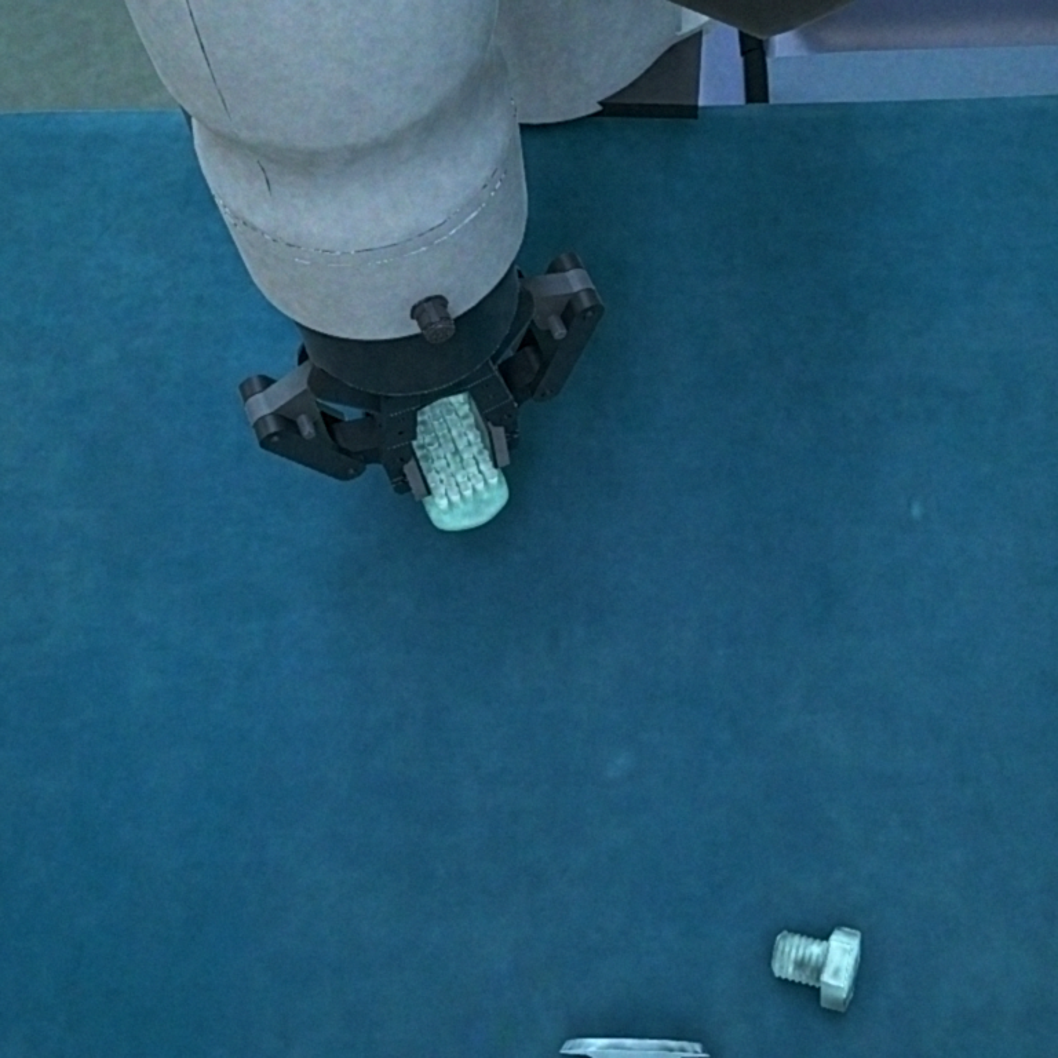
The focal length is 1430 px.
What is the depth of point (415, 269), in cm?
38.7
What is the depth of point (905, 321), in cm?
68.1
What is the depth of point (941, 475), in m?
0.65
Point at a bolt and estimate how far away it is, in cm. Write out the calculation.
Pixel: (835, 973)
Edges: (773, 955), (856, 972)
Apparent size = √((856 − 773)² + (972 − 955)²) = 85 px
Physical size ≈ 3.3 cm
Depth = focal length × physical size ÷ apparent size = 1430 × 3.3 ÷ 85 = 55.5 cm
